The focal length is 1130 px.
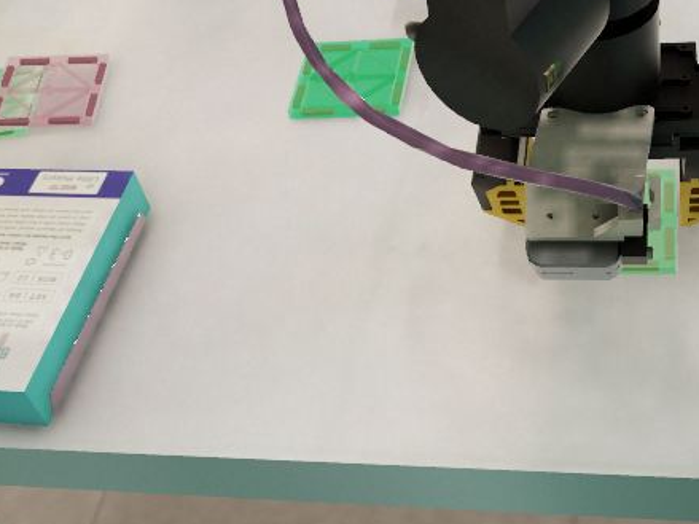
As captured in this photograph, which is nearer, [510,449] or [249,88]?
[510,449]

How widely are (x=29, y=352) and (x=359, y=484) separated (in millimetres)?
187

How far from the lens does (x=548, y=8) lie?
423 mm

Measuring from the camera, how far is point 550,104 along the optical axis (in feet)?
1.754

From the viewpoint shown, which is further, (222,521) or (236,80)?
(222,521)

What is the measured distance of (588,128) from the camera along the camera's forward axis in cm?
51.3

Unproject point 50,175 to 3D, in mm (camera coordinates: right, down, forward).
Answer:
(-183, -53, 700)

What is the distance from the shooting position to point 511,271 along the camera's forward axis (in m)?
0.618

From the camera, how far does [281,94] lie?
764mm

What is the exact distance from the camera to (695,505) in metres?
0.530

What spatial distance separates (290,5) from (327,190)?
238mm

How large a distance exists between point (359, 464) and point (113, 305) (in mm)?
191

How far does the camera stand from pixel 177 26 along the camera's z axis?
0.843 m

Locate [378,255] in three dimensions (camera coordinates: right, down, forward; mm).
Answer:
(16, -4, 646)

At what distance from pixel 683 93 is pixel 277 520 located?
99.1 cm

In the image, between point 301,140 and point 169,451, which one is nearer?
point 169,451

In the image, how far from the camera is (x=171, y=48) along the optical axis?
2.707 ft

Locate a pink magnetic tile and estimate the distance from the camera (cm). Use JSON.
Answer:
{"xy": [74, 102], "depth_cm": 78.8}
